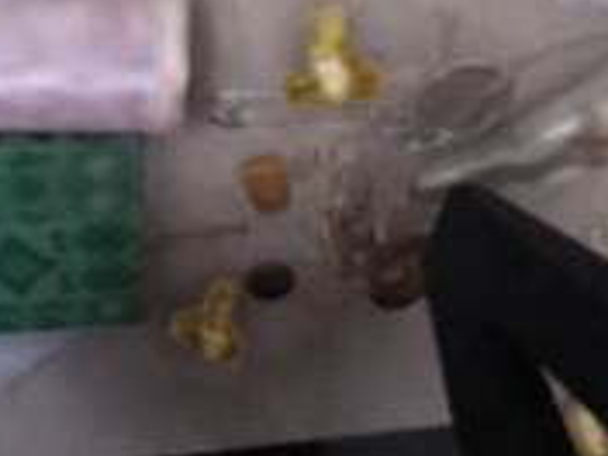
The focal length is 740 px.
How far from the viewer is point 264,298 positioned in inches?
7.42

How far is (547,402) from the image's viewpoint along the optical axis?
0.276 feet

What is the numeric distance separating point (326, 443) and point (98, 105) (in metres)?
1.654

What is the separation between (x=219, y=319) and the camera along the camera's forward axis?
18.1 centimetres

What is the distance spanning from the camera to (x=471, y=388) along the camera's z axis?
0.283 ft

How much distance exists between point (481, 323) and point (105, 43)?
0.064 meters

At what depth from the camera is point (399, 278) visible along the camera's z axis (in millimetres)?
183

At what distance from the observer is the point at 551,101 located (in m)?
0.160

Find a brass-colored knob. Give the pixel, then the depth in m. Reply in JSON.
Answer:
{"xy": [219, 343], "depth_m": 0.178}

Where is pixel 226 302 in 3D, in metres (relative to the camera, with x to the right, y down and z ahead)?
(-0.020, 0.017, 0.181)

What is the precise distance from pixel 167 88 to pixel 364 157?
5.9 cm

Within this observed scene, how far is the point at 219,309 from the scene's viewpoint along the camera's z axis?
0.593 ft

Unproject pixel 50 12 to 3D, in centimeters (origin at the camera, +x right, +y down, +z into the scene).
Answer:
(-3.8, -3.3, 10.4)

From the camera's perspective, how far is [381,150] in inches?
6.42
